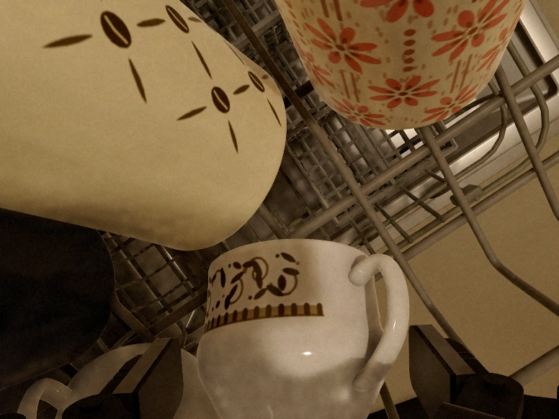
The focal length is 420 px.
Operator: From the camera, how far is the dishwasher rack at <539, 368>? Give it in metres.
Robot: Approx. 0.128 metres
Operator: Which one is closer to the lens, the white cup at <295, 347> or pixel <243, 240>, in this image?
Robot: The white cup at <295, 347>
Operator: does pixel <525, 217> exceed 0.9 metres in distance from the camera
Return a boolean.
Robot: False
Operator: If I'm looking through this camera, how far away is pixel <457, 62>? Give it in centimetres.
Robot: Approx. 11.9 centimetres
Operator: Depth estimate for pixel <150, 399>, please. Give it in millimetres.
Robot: Approx. 113 millimetres
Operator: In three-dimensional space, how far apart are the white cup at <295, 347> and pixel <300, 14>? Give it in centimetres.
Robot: Approx. 9.1 centimetres
